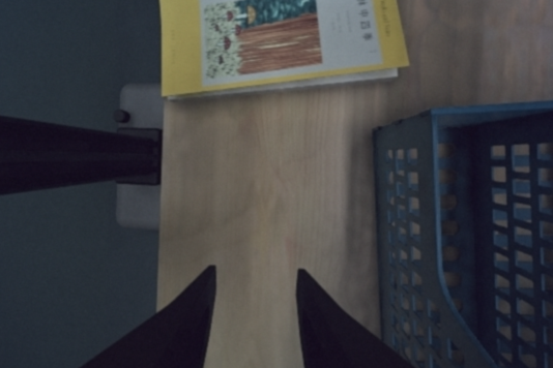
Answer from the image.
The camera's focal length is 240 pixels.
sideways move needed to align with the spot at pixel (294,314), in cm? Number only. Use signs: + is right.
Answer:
3.8
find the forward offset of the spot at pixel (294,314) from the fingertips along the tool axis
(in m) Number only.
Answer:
0.102
